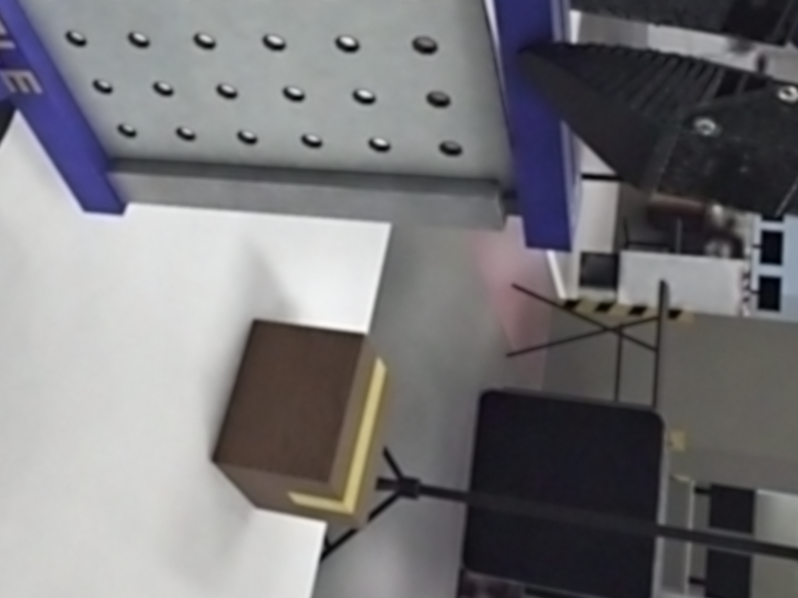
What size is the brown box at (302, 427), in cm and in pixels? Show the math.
Physical size ≈ 12.8 cm
Endpoints: (283, 514), (325, 326)
Size in pixels = sqrt((325 - 283)^2 + (514 - 326)^2) = 193 px
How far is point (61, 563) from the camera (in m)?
0.558
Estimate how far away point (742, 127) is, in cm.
29.2
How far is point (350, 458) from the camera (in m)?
0.705
